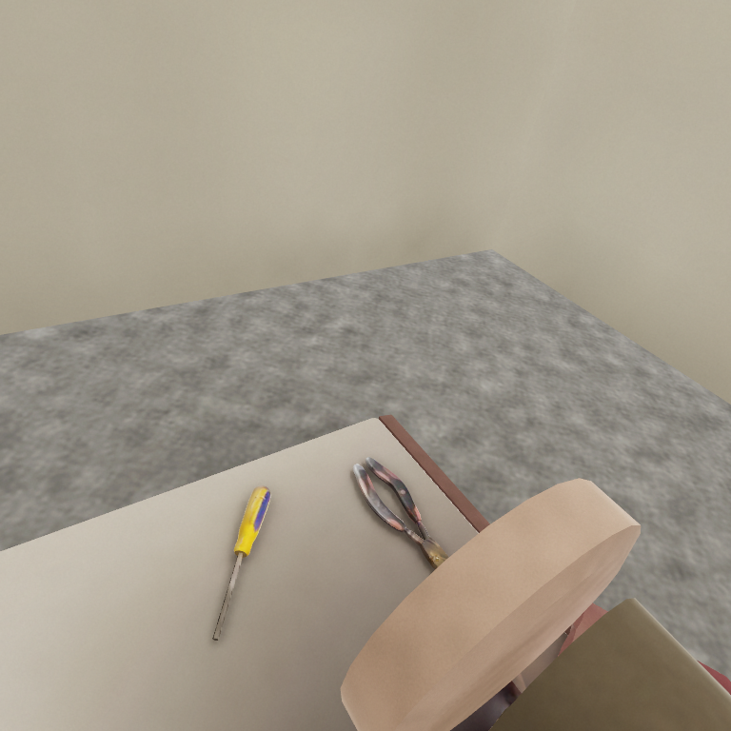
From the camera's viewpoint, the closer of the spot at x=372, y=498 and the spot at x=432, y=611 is the spot at x=432, y=611.
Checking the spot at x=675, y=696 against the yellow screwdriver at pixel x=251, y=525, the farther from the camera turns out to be the yellow screwdriver at pixel x=251, y=525.
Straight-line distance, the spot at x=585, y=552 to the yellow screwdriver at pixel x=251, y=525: 0.34 m.
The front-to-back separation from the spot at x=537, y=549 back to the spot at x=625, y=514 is 0.04 m.
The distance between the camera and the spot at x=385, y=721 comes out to 0.18 m.
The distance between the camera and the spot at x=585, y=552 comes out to 0.18 m.
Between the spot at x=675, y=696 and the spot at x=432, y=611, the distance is 0.08 m.
